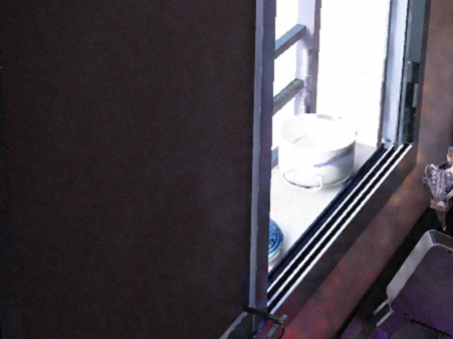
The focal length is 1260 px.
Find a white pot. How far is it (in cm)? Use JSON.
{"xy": [320, 159], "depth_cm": 257.2}
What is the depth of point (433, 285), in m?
1.80
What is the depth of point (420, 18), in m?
2.56
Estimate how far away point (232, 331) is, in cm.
201.7
